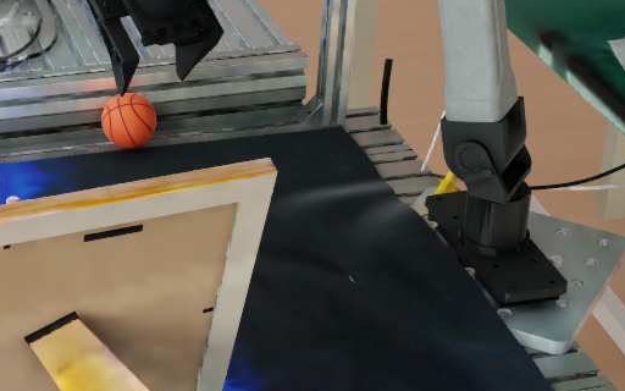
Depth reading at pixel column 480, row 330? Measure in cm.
151
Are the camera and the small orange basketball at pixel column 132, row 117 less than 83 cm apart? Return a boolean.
False
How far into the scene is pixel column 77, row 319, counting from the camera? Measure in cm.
113
